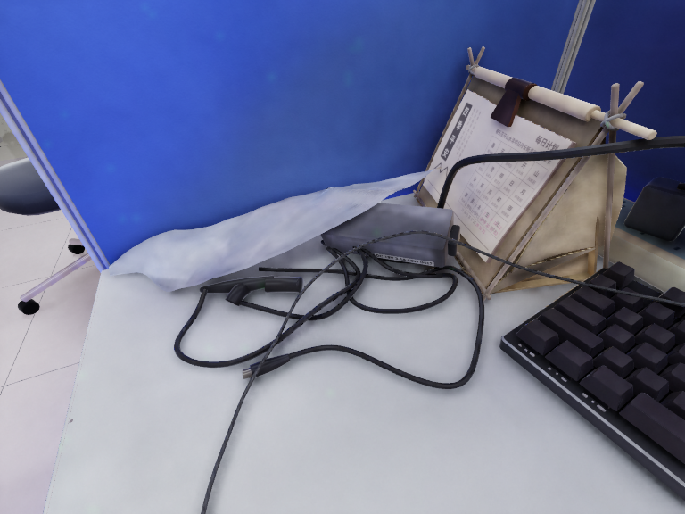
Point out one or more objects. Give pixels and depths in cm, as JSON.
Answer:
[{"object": "white sheet", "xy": [205, 245], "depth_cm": 34.1}, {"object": "thin dark grey cable", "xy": [416, 231], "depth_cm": 26.8}]

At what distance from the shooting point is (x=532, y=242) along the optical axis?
272mm

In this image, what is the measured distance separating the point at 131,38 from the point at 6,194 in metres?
1.10

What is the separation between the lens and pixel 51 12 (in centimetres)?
24.2

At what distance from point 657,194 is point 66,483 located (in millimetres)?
491

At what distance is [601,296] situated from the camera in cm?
24.9

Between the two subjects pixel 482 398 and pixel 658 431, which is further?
pixel 482 398

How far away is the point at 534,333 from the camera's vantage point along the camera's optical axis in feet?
0.76

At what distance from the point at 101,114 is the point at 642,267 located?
498 mm

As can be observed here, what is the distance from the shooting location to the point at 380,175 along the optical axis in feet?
1.40

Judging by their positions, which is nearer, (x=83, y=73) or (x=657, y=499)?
(x=657, y=499)

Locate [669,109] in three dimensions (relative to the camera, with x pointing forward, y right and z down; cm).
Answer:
(35.9, 35.3, -15.9)

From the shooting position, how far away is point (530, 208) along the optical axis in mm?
258

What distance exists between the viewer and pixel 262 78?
1.038 ft

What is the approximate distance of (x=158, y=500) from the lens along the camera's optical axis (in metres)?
0.19

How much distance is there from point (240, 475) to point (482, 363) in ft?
0.59

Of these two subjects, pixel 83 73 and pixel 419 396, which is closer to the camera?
pixel 419 396

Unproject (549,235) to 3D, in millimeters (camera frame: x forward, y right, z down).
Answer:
(277, 172, -18)
